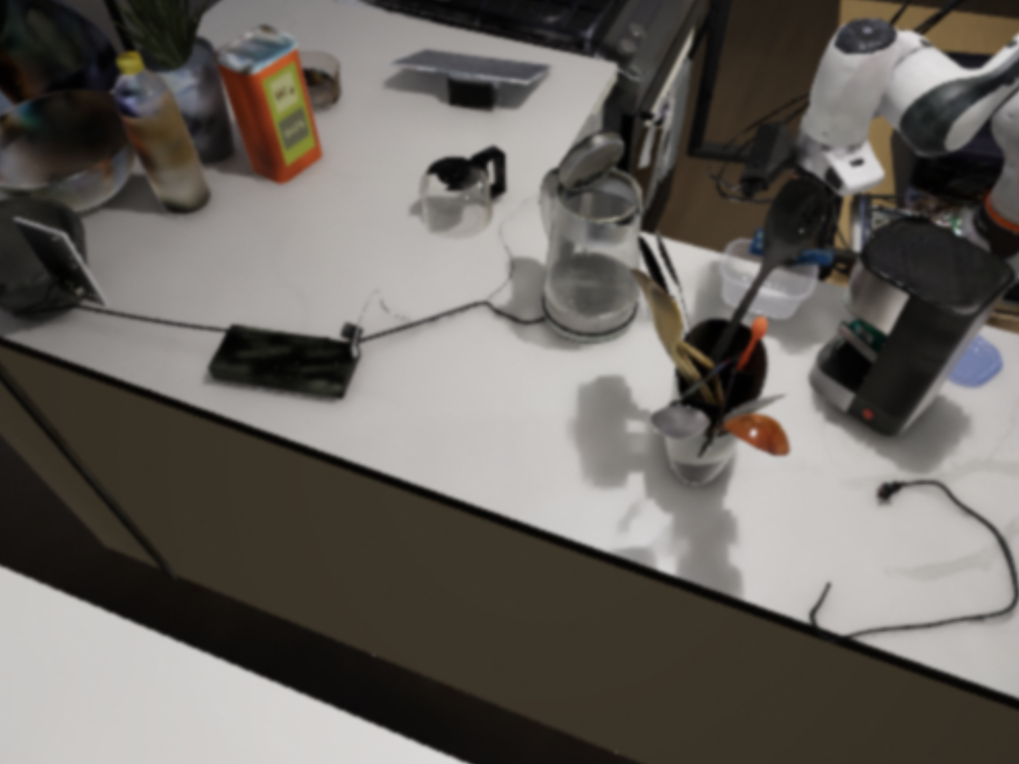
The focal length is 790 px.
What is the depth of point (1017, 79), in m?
0.969
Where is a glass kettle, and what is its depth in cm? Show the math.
Pixel: (585, 276)
Edge pixels: (591, 134), (591, 332)
Apparent size = 332 - 134 = 198 px
Actual size ≈ 29.9 cm
Depth = focal length · actual size / apparent size = 790 · 29.9 / 198 = 119.3 cm
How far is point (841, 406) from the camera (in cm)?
120.2
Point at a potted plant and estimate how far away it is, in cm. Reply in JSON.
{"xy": [162, 36], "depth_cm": 130.7}
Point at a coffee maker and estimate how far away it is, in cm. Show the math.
Pixel: (937, 313)
Edge pixels: (841, 409), (957, 234)
Apparent size = √((957 - 841)² + (409 - 234)²) = 210 px
Actual size ≈ 28.6 cm
Depth = focal length · actual size / apparent size = 790 · 28.6 / 210 = 107.6 cm
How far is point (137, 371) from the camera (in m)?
1.221
